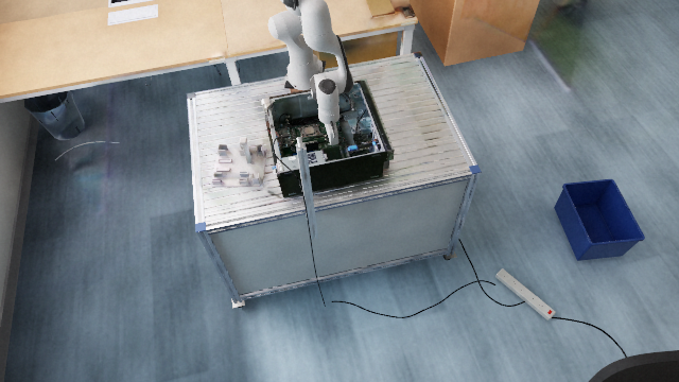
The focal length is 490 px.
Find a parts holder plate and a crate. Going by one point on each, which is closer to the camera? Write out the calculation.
Parts holder plate: at (234, 166), depth ≈ 212.2 cm
Crate: at (603, 230), depth ≈ 284.7 cm
Comparison: 212.2 < 284.7
Closer to the camera: parts holder plate
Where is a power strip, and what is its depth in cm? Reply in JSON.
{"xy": [536, 305], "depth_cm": 256.0}
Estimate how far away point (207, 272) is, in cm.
273.4
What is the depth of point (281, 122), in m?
2.24
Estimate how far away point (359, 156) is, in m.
1.92
